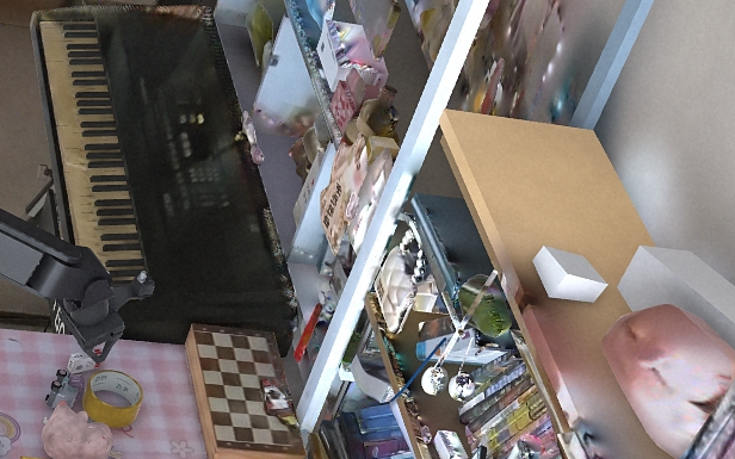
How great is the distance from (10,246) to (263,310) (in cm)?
55.9

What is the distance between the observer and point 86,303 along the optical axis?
2.662 m

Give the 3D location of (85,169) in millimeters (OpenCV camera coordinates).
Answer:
(-496, -105, 3251)

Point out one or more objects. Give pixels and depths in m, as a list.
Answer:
- pink plush toy [82, 445]: 2.653 m
- white quilted handbag [403, 279]: 2.609 m
- yellow tape roll [107, 376]: 2.821 m
- wooden chess box [221, 364]: 2.902 m
- white box [563, 268]: 2.222 m

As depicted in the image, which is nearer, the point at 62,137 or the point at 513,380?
the point at 513,380

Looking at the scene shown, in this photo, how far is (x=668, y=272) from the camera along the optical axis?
2153 mm

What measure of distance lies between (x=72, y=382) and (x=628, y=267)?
952 mm

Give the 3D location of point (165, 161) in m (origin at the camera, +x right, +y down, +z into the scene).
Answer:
(-0.359, -0.121, 3.283)

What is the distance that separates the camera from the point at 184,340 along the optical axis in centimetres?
299.8

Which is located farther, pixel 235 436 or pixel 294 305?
pixel 294 305

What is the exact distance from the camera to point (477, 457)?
2.386 m

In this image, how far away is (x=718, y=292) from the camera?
2.110 m

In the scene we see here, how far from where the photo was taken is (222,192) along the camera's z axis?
3239mm

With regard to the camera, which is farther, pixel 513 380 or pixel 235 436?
pixel 235 436

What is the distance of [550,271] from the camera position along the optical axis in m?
2.244

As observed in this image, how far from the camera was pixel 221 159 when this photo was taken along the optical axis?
3314 mm

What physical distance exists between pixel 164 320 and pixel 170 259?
0.139 meters

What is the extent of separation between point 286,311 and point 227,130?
49.1cm
